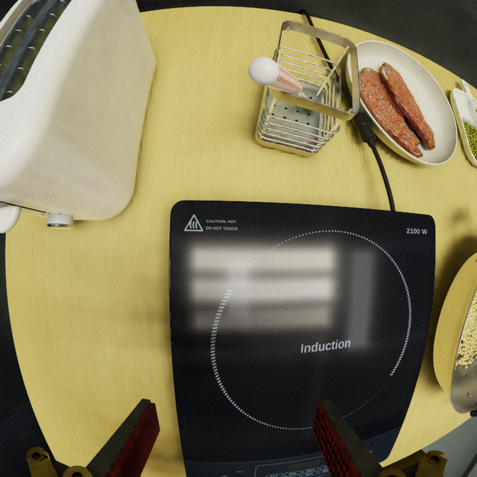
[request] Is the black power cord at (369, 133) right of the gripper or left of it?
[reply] right
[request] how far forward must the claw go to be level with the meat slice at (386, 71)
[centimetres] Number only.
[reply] 11.6
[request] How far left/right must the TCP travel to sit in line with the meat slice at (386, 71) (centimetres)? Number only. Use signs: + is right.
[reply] 21.2
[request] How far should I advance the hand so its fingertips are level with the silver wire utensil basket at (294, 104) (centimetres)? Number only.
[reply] 3.7
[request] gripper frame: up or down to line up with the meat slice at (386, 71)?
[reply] up
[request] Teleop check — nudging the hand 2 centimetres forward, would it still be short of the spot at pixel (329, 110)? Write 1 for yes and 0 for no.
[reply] 1
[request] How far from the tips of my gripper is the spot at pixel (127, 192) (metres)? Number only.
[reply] 0.203
